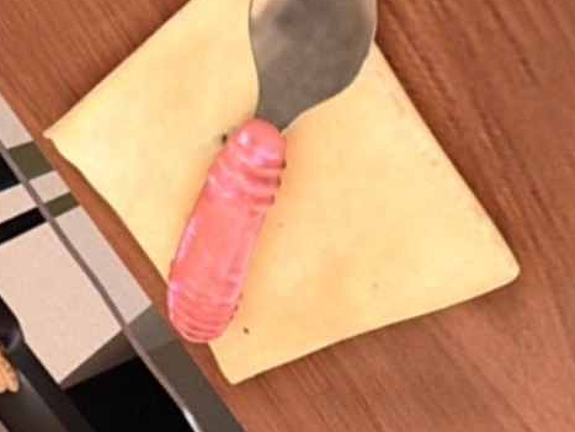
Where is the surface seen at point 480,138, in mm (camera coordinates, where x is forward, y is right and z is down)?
(117, 49, -20)

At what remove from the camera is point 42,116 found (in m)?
0.18

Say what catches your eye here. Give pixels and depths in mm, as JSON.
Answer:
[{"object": "red handled utensil", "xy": [325, 24], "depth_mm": 112}]

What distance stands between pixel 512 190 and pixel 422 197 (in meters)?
0.02

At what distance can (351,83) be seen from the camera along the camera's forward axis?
0.11 metres

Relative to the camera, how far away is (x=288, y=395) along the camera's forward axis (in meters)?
0.19

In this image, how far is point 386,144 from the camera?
0.12 m

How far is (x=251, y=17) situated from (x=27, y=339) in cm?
174.3

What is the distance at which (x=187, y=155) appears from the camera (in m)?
0.15

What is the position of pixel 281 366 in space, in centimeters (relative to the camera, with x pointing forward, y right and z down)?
(18.2, 0.0, 5.1)

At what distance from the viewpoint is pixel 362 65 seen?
4.30 inches

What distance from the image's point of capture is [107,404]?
24.53 inches

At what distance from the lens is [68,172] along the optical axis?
18.7 centimetres
